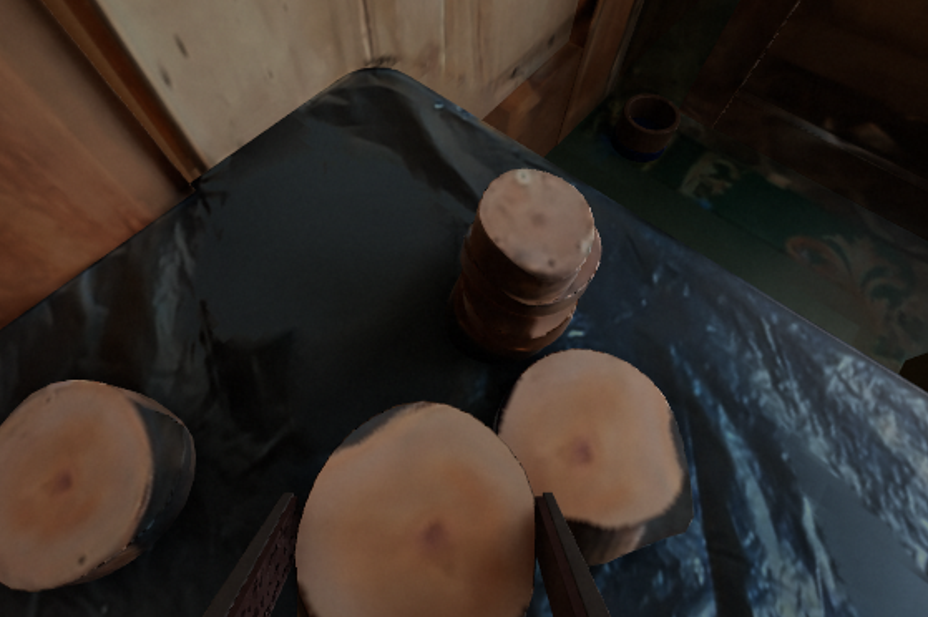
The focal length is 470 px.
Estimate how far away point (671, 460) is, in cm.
20.8
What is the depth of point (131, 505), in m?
0.200
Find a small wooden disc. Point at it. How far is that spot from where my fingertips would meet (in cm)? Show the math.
Where the fingertips would meet: pixel (418, 520), depth ≈ 16.7 cm
Small wooden disc: pixel (528, 339), depth ≈ 21.5 cm
Ahead = object depth - fingertip depth = 21.5 - 16.7 = 4.8 cm
Right of the fingertips ≈ 4.8 cm
Down from the fingertips ≈ -5.9 cm
Total distance = sqrt(ahead^2 + right^2 + down^2) = sqrt(4.8^2 + 4.8^2 + (-5.9)^2) = 9.0 cm
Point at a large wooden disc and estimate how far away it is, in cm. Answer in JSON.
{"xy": [107, 490], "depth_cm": 20.2}
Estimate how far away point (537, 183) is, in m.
0.207
